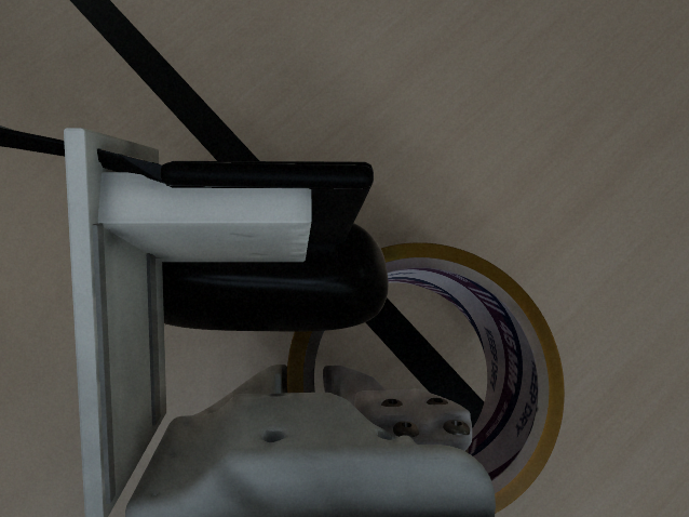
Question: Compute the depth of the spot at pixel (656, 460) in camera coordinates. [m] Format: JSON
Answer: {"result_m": 0.266}

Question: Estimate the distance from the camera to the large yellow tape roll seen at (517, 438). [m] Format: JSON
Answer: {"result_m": 0.176}

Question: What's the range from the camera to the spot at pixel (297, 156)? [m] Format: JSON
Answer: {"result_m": 0.267}

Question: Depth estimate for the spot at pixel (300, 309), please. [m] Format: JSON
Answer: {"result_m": 0.116}

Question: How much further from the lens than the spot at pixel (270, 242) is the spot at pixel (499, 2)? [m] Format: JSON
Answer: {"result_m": 0.207}

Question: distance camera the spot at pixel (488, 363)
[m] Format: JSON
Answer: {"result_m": 0.215}

